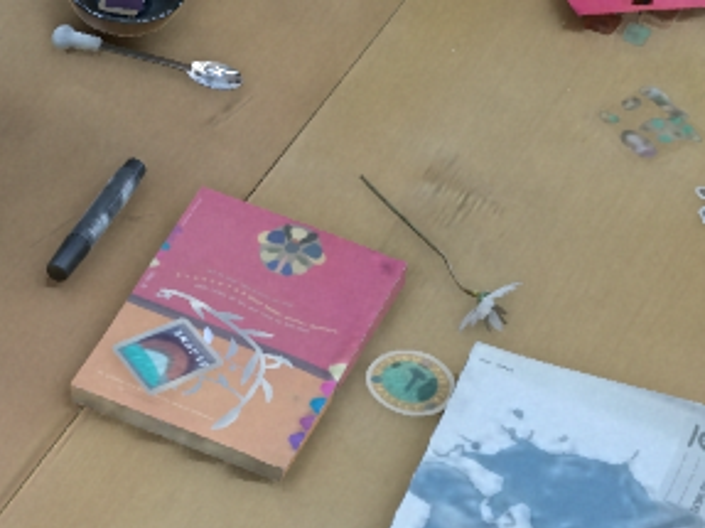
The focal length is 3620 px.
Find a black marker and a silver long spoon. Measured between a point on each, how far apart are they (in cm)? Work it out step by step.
Black marker: at (104, 217), depth ≈ 263.7 cm
Silver long spoon: at (65, 35), depth ≈ 277.8 cm
Difference across the image ≈ 15.2 cm
Depth difference = 277.8 − 263.7 = 14.1 cm
Total distance = √(difference across the image² + depth difference²) = √(15.2² + 14.1²) = 20.7 cm
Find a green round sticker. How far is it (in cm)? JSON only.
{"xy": [413, 374], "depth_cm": 257.8}
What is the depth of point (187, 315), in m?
2.577
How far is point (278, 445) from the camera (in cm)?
250.2
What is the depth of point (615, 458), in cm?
249.6
